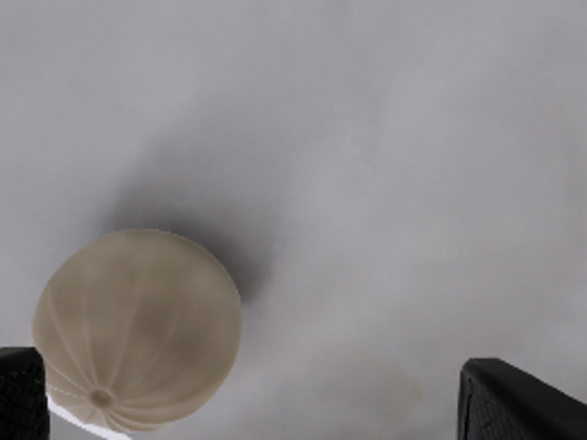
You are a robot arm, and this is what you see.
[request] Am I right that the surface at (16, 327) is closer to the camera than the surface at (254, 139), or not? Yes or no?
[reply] No
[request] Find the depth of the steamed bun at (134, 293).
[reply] 0.104 metres
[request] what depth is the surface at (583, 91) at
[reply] 0.108 metres
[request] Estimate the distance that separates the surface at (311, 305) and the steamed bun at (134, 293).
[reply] 0.057 metres
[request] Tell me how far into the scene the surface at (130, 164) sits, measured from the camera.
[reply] 0.122 metres
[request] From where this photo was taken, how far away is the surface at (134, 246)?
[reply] 0.111 metres
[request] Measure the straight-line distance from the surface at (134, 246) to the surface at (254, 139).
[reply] 0.039 metres
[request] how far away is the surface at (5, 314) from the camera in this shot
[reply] 0.149 metres
